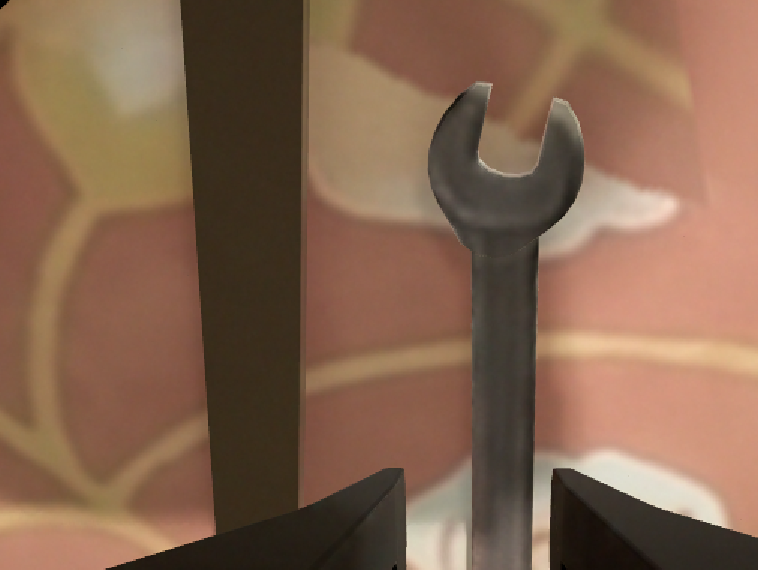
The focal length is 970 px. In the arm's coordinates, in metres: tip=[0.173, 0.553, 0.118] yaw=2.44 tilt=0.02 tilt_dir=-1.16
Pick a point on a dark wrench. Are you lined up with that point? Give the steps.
Dark wrench: at (526, 213)
Going straight down, the gripper lands at: (479, 445)
Offset right in the image ≈ 0.007 m
Offset up in the image ≈ 0.037 m
Image right, in the arm's axes = (cos(yaw), sin(yaw)) = (cos(2.44), sin(2.44)) = (-0.764, 0.645)
Image up, in the arm's axes = (-sin(yaw), cos(yaw)) = (-0.645, -0.764)
Move = offset right × image right + offset up × image up = 0.007 × (-0.764, 0.645) + 0.037 × (-0.645, -0.764) = (-0.029, -0.024) m
Target = tip + move = (0.173, 0.553) + (-0.029, -0.024) = (0.144, 0.529) m
Distance to move = √((-0.029)² + (-0.024)²) = 0.038 m
Lined up (within 0.02 m)? 0.038 ≥ 0.02, so no
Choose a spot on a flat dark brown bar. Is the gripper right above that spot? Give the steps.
Flat dark brown bar: at (220, 39)
Going straight down, the gripper lands at: (479, 445)
Offset right in the image ≈ -0.035 m
Offset up in the image ≈ 0.060 m
Image right, in the arm's axes = (cos(yaw), sin(yaw)) = (cos(2.44), sin(2.44)) = (-0.764, 0.645)
Image up, in the arm's axes = (-sin(yaw), cos(yaw)) = (-0.645, -0.764)
Move = offset right × image right + offset up × image up = -0.035 × (-0.764, 0.645) + 0.060 × (-0.645, -0.764) = (-0.012, -0.068) m
Target = tip + move = (0.173, 0.553) + (-0.012, -0.068) = (0.161, 0.485) m
Distance to move = √((-0.012)² + (-0.068)²) = 0.069 m
Lined up (within 0.02 m)? 0.069 ≥ 0.02, so no
